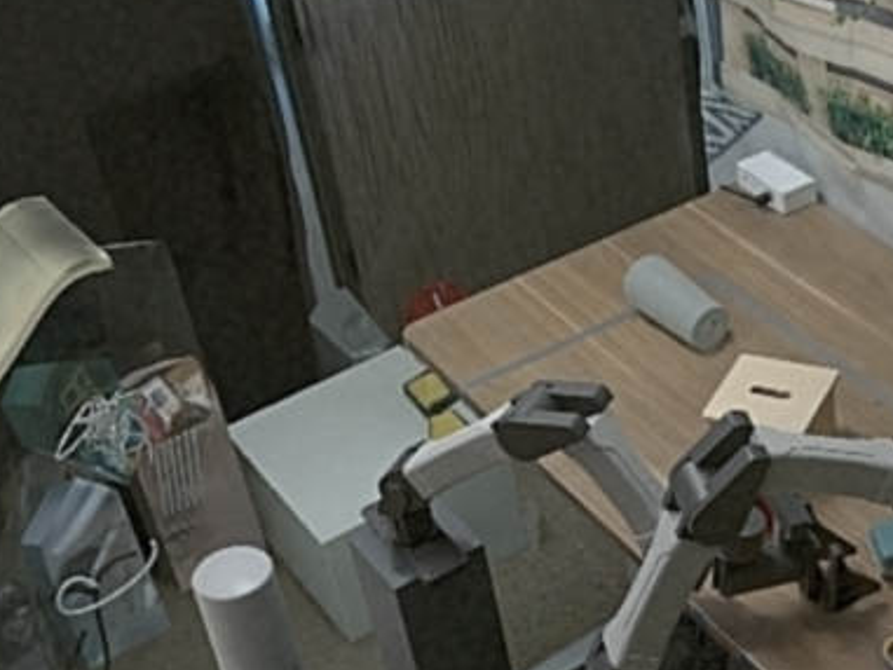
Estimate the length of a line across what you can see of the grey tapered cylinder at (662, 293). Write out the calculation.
True size ~ 18.7 cm
Endpoints: (631, 267), (719, 340)
Size in the image = sqrt((719 - 631)**2 + (340 - 267)**2) = 114 px
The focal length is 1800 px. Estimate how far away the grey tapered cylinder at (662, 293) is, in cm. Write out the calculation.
Distance from the camera = focal length * true size / size in the image = 1800 * 18.7 / 114 = 295.3 cm
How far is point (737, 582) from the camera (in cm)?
222.2
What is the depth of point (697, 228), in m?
3.045
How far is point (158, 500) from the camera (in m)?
3.621
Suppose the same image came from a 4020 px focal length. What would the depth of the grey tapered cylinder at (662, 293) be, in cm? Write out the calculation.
Distance from the camera = focal length * true size / size in the image = 4020 * 18.7 / 114 = 659.4 cm
